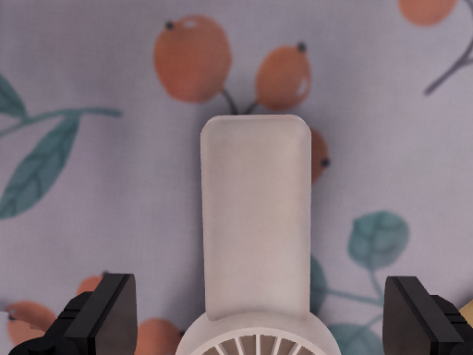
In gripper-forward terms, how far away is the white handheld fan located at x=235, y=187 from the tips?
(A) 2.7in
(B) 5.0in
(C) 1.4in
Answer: (C)
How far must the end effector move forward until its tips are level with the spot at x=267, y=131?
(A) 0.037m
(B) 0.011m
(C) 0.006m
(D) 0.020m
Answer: (A)
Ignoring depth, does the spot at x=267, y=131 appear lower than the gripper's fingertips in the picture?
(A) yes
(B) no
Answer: (B)
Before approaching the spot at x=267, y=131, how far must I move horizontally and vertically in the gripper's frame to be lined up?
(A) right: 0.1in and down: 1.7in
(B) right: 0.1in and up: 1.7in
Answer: (B)
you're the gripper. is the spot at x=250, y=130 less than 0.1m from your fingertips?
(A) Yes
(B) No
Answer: (A)
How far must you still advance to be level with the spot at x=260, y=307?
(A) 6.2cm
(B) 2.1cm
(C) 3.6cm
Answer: (C)
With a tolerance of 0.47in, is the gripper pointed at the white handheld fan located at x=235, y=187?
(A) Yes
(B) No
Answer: (B)
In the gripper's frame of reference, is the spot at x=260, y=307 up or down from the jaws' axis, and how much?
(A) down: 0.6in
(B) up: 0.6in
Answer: (A)
